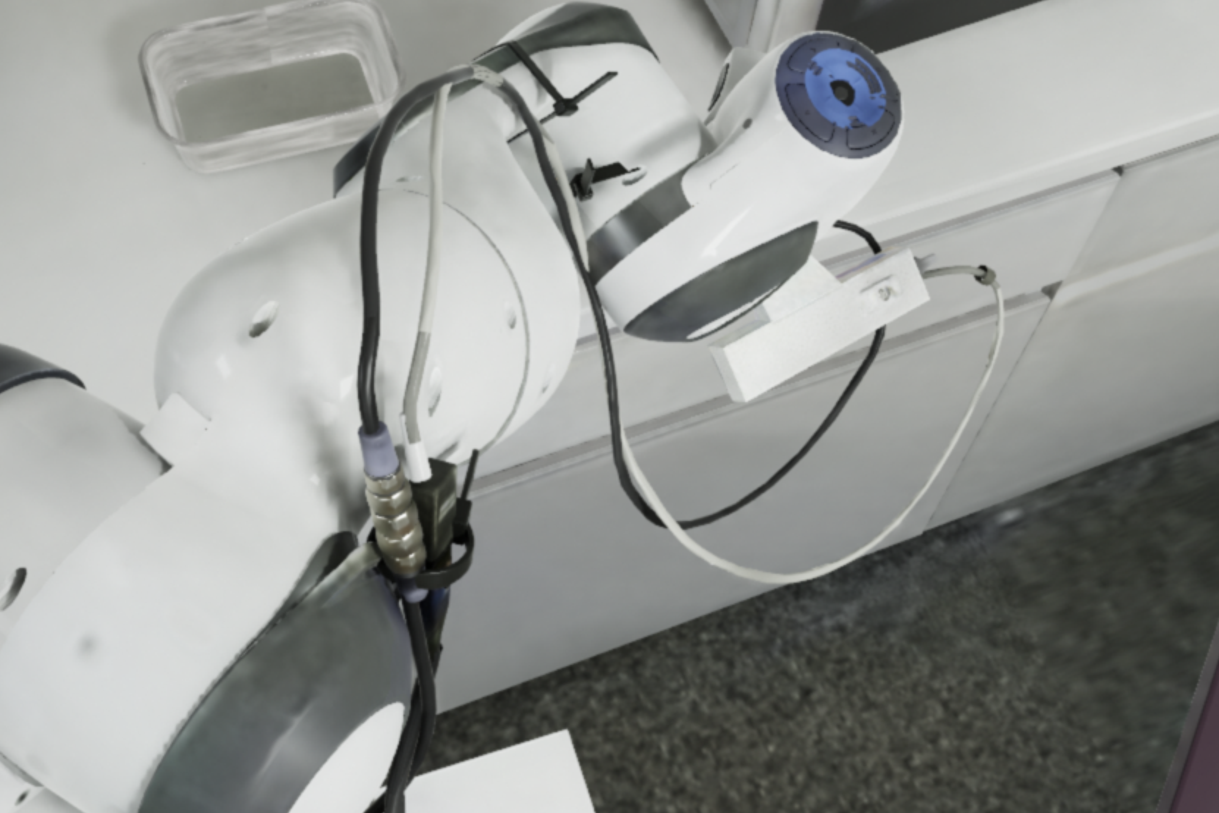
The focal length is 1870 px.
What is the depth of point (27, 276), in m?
1.28
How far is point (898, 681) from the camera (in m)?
2.13
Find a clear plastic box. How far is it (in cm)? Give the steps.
Position in the image: (343, 46)
Edge pixels: (151, 109), (398, 54)
Size in the image = sqrt((398 - 151)**2 + (109 - 54)**2) = 253 px
Real size ~ 17.7 cm
Depth = focal length * real size / size in the image = 1870 * 17.7 / 253 = 130.8 cm
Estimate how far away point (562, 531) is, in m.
1.65
